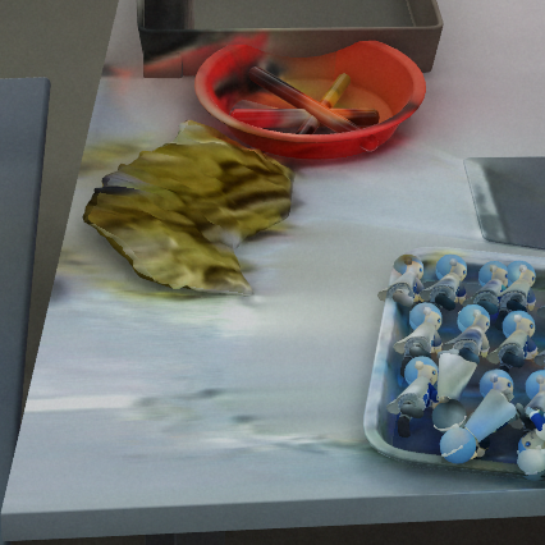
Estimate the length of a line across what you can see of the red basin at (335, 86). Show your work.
Actual size ~ 19.2 cm
Edge pixels: (200, 104), (424, 97)
Size in pixels = sqrt((424 - 200)**2 + (104 - 97)**2) = 224 px
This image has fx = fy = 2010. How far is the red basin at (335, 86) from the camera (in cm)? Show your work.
Depth = focal length * actual size / size in pixels = 2010 * 19.2 / 224 = 172.3 cm
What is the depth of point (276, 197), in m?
1.631
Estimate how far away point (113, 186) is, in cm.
161.8
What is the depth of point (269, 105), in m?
1.775
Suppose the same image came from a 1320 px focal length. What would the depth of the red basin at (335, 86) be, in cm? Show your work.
Depth = focal length * actual size / size in pixels = 1320 * 19.2 / 224 = 113.1 cm
